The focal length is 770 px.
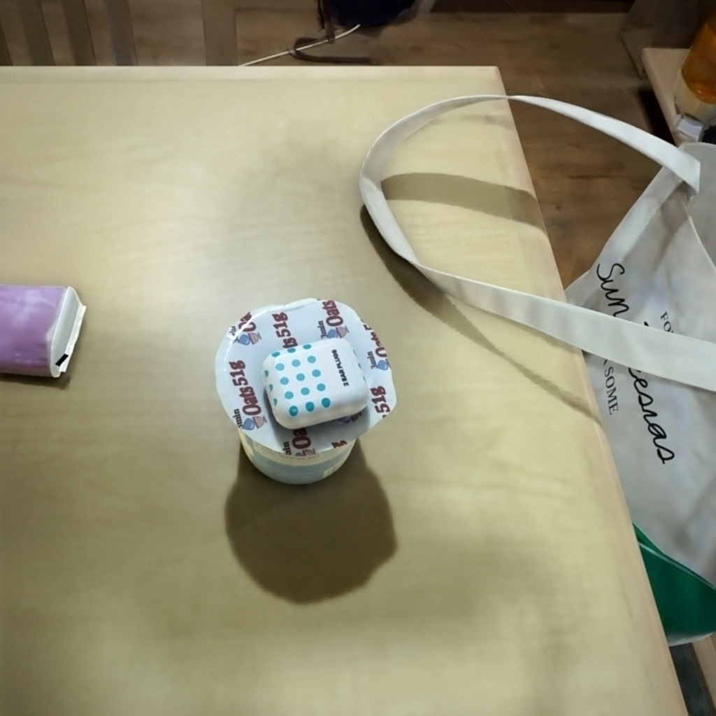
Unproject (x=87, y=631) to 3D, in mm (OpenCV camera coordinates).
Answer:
(-149, 151, 426)

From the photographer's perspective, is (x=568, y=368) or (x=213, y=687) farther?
(x=568, y=368)

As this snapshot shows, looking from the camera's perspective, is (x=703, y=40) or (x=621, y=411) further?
(x=703, y=40)

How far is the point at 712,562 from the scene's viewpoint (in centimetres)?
53.2

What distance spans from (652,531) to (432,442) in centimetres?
20.1

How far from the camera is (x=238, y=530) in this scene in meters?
0.46

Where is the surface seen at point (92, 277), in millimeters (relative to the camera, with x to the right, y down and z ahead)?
(-186, -57, 541)

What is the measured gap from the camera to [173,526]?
0.46 metres

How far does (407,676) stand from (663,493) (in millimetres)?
253

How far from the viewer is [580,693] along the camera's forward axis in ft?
1.43

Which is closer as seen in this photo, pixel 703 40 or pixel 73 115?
pixel 73 115

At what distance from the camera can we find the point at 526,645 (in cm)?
44.5

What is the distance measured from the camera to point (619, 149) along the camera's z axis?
176.4cm

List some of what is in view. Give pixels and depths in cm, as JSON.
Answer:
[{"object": "white case", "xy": [314, 397], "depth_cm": 39.4}]

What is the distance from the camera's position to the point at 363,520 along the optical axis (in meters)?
0.47

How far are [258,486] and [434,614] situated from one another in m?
0.13

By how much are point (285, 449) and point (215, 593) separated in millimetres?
106

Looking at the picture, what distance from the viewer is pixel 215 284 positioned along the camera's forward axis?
0.55 meters
